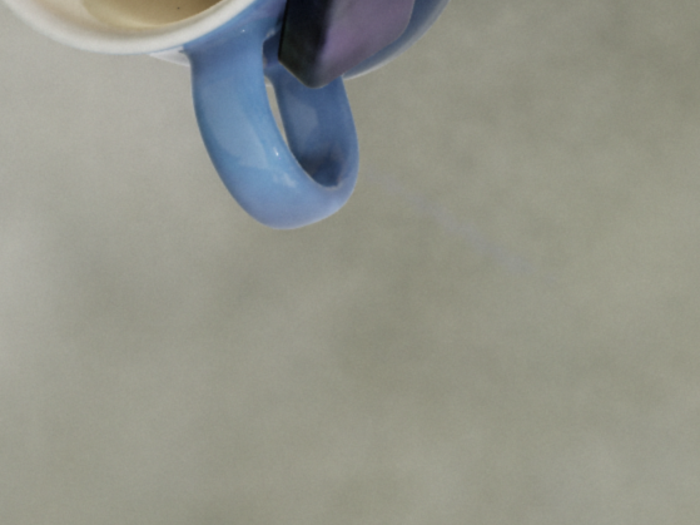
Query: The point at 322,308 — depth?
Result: It's roughly 38.3 centimeters from the lens.
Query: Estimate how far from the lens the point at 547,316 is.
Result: It's about 38.2 centimeters away.
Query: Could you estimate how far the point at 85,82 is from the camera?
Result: The depth is 40.0 centimeters.
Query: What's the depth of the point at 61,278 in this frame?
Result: The point at 61,278 sits about 38.5 centimeters away.
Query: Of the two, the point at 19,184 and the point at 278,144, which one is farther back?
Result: That's the point at 19,184.
